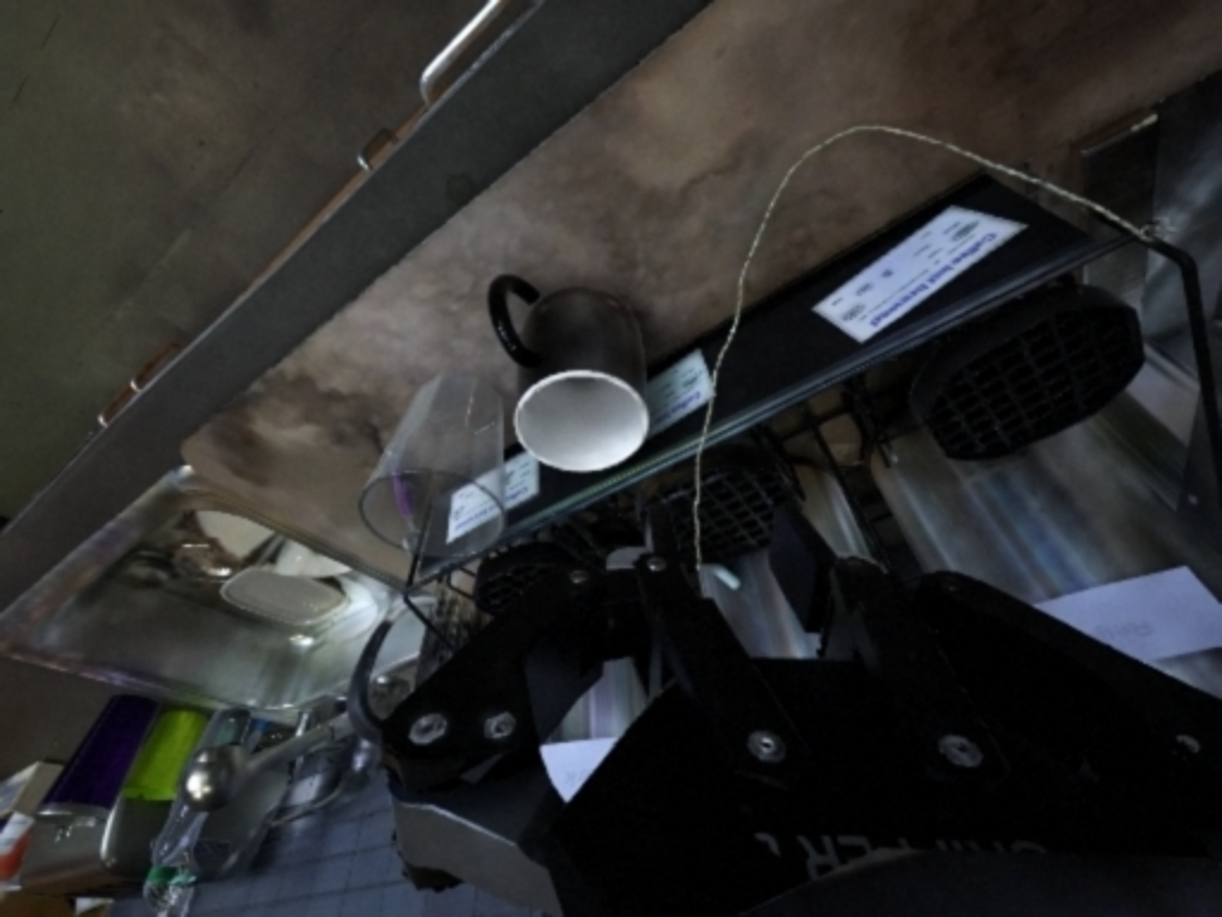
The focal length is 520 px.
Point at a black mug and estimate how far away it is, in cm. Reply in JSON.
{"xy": [578, 359], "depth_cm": 29.6}
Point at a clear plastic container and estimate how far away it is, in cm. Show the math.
Pixel: (409, 509)
Edges: (431, 380), (431, 556)
Size in the image = 556 - 380 = 176 px
Physical size ~ 12.9 cm
Distance from the camera = focal length * physical size / size in the image = 520 * 12.9 / 176 = 38.1 cm
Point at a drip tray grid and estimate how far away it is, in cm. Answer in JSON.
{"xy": [1041, 388], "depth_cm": 29.9}
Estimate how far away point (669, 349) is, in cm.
39.7
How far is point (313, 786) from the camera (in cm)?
100.2
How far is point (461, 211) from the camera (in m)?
0.318
